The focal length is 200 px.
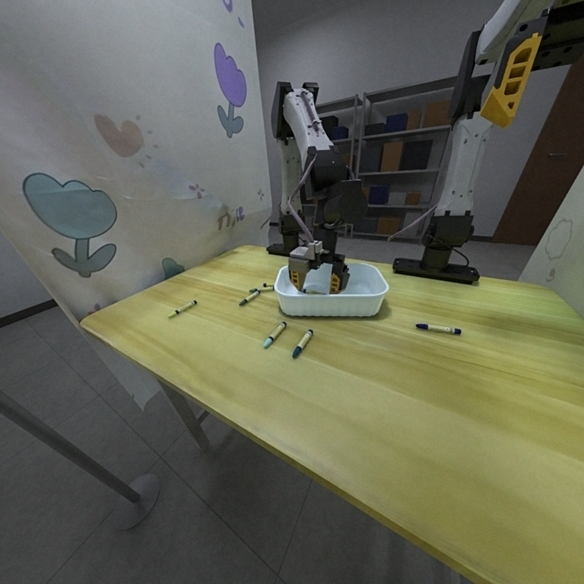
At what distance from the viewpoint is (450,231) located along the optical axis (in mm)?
467

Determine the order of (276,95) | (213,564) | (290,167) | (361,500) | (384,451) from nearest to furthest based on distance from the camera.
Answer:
(361,500) → (384,451) → (276,95) → (290,167) → (213,564)

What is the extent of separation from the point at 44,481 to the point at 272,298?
4.099ft

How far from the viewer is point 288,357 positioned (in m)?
0.347

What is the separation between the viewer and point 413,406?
0.870 feet

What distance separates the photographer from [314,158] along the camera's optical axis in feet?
1.242

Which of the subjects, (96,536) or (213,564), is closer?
(213,564)

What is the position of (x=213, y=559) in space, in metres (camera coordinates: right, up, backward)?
(-0.245, -0.831, -0.620)

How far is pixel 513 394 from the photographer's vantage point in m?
0.271

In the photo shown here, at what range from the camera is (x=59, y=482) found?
0.803m

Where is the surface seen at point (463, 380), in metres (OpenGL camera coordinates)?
(0.252, -0.129, -0.293)

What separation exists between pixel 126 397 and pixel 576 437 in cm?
157.5

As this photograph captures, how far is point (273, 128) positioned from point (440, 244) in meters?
0.534

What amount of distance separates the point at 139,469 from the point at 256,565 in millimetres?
577

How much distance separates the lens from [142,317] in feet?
1.561

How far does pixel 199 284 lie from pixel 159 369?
31.1 centimetres

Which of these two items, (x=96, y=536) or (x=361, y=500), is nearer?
(x=361, y=500)

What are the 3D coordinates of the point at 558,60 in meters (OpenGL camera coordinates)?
(0.289, 0.251, -0.217)

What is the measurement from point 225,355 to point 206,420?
85.8cm

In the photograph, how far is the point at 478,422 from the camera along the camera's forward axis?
0.244 metres

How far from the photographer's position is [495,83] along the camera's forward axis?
0.207 m

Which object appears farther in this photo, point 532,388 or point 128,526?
point 128,526

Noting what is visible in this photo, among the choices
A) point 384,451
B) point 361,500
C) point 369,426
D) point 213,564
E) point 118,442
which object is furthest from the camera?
point 118,442
